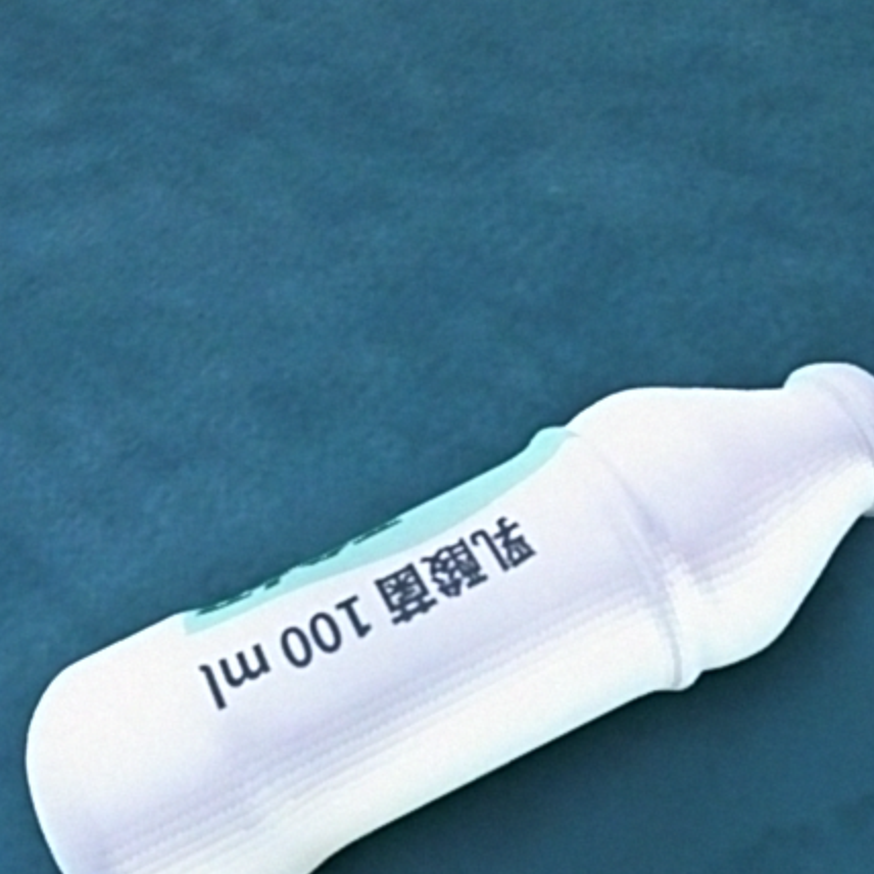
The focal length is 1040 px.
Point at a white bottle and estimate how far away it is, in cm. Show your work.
Pixel: (137, 821)
Endpoints: (49, 842), (861, 435)
Size in pixels = sqrt((861 - 49)^2 + (842 - 435)^2) = 908 px
Real size: about 10.9 cm
Depth = focal length * real size / size in pixels = 1040 * 10.9 / 908 = 12.5 cm
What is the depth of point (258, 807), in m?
0.118
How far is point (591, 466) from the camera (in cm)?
12.5
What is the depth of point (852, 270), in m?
0.175
